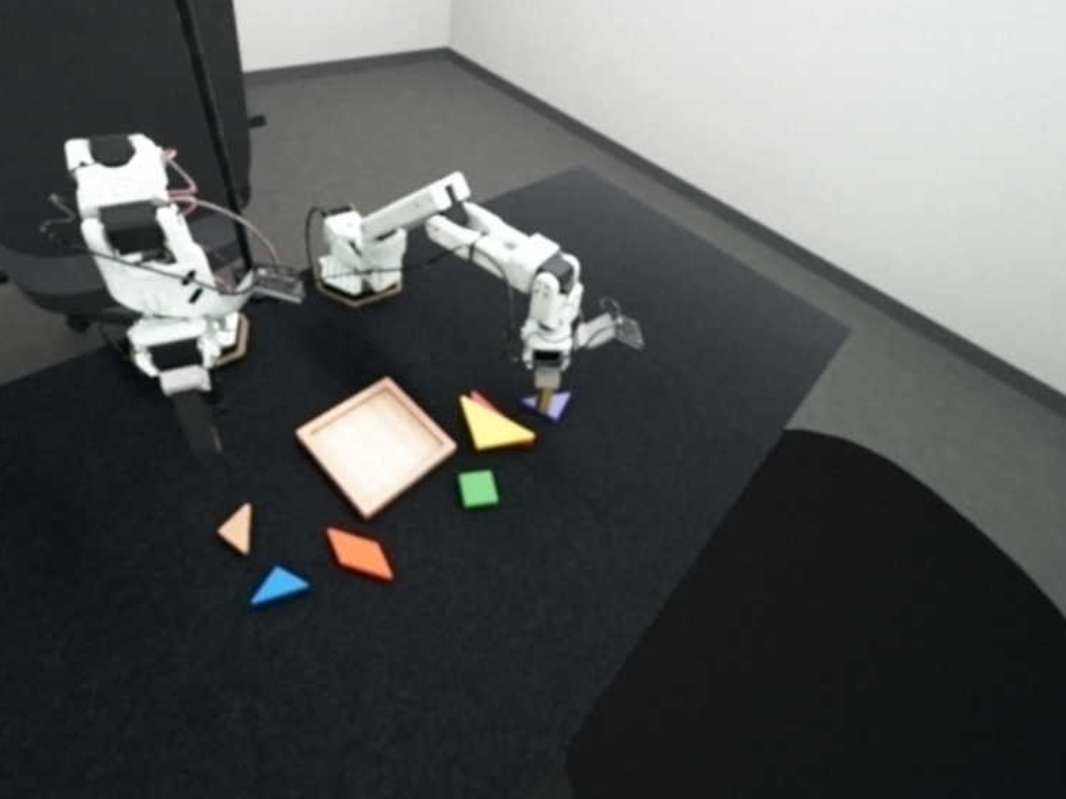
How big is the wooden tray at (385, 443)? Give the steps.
True span ~ 12.4 cm
Edges: (330, 476), (418, 408)
Span in pixels = sqrt((418 - 330)**2 + (476 - 408)**2) = 111 px
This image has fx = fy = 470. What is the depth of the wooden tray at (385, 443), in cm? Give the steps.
Depth = focal length * true span / span in pixels = 470 * 12.4 / 111 = 52.5 cm
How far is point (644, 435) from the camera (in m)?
0.593
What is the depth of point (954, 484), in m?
1.632
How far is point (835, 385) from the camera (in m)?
1.857
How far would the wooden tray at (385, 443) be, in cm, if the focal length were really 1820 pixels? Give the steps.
Depth = focal length * true span / span in pixels = 1820 * 12.4 / 111 = 203.3 cm
